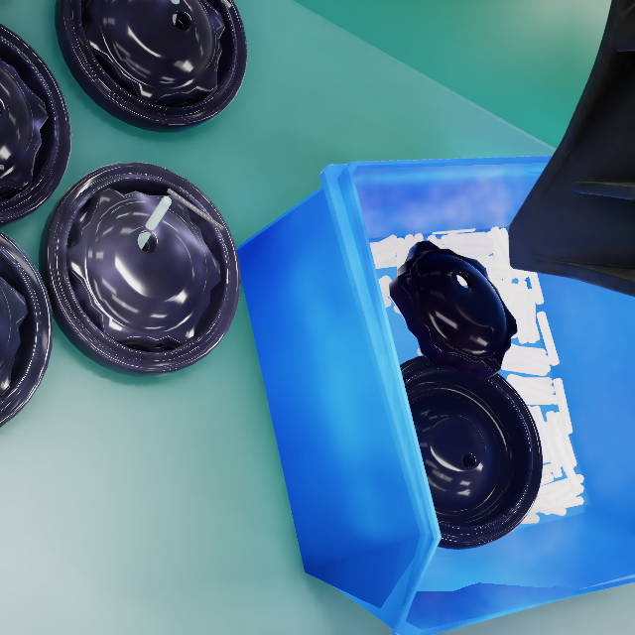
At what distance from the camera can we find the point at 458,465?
424mm

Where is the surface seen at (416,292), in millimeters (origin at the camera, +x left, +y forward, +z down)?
(-31, 428, -8)

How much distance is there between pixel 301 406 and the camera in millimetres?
399

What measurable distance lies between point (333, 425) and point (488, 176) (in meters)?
0.089

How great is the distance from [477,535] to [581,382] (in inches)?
2.89

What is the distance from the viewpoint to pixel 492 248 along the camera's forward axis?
0.469 meters

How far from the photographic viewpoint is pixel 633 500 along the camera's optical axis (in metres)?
0.451

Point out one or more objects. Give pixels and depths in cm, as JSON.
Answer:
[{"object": "white pin", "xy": [562, 406], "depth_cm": 46.4}, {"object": "black scalloped disc", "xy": [466, 314], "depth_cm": 42.9}]

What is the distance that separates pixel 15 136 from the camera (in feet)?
1.243

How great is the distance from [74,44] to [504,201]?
0.145 metres

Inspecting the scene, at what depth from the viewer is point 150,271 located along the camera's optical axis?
1.273 ft

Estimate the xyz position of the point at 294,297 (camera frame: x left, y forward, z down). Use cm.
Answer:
(0.7, 39.6, -0.6)

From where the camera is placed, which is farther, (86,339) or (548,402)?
(548,402)

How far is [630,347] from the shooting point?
1.455 feet

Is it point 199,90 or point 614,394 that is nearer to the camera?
point 199,90

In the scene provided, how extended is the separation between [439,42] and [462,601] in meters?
0.231

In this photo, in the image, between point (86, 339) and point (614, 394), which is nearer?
point (86, 339)

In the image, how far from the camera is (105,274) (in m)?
0.383
